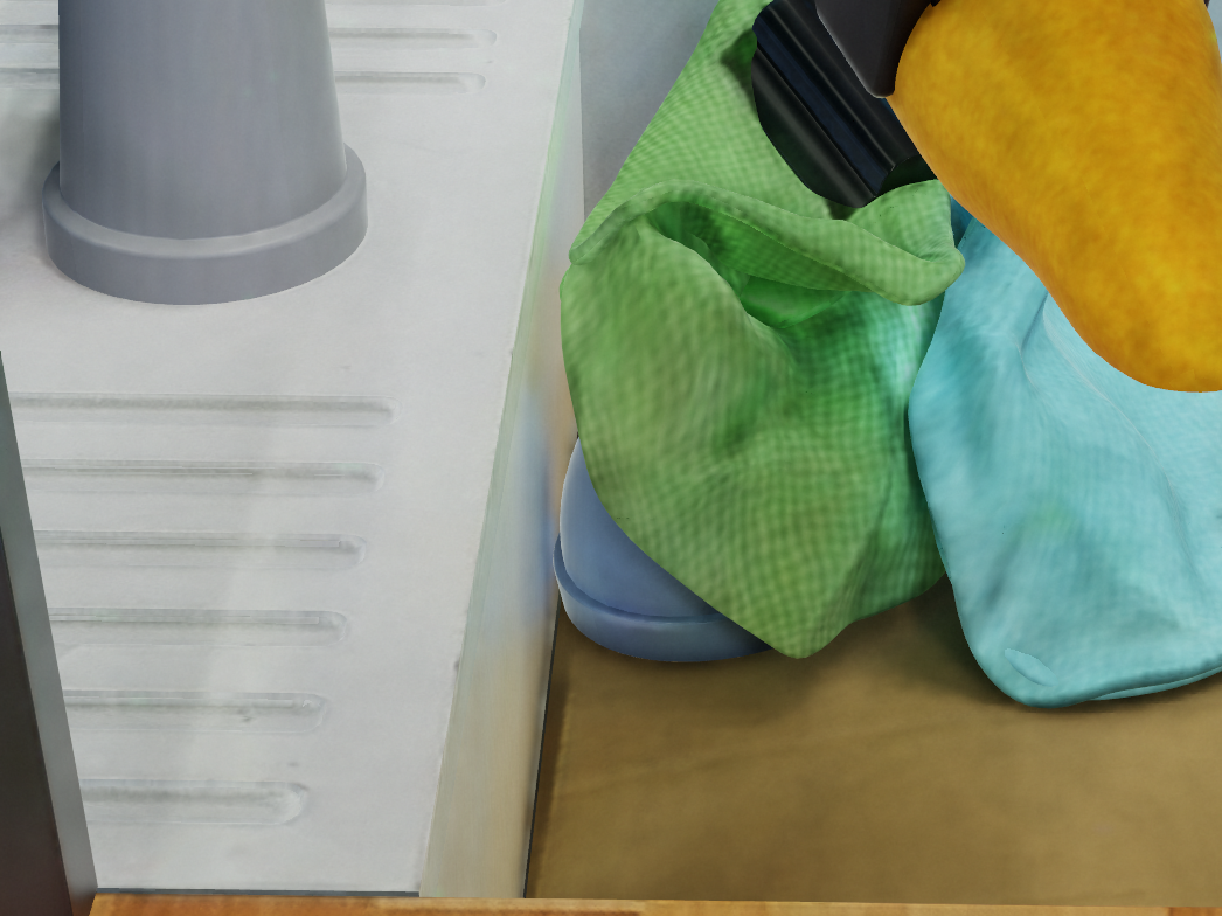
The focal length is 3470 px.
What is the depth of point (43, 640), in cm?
37.7
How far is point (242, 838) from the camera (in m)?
0.41
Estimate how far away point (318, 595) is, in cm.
45.0
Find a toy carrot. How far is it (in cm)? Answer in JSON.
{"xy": [1112, 141], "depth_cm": 39.2}
